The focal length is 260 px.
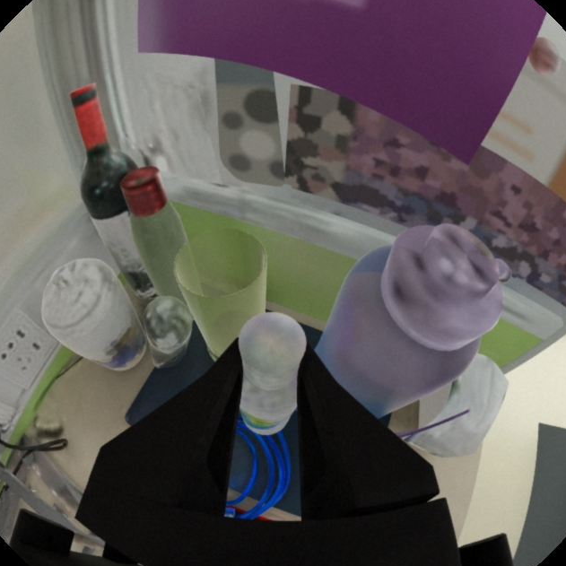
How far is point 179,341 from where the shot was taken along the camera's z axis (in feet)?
0.834

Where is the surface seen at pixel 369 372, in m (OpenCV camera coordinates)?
(0.055, 0.058, 0.155)

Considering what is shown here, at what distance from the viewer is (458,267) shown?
0.110m

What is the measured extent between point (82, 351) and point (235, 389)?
0.220 meters

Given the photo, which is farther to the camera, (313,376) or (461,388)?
(461,388)

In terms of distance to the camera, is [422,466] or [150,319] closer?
[422,466]

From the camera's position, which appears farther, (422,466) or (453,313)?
(453,313)

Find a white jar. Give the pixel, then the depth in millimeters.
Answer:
(122,345), 247 millimeters

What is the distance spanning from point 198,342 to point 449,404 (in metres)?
0.295

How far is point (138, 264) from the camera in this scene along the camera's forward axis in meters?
0.297

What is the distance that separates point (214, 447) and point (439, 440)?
224mm

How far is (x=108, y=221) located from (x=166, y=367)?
187 mm

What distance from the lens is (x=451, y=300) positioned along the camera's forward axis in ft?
0.375

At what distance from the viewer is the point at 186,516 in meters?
0.028

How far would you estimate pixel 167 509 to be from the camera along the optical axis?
0.029 m

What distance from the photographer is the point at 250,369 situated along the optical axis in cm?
9.0

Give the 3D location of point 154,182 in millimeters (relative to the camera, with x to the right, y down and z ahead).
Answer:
(-106, -83, 188)

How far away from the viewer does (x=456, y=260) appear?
11.4 cm

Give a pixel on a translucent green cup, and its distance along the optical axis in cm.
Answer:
(225, 280), 27.5 cm

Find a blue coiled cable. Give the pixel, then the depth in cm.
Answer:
[281, 490], 21.0 cm
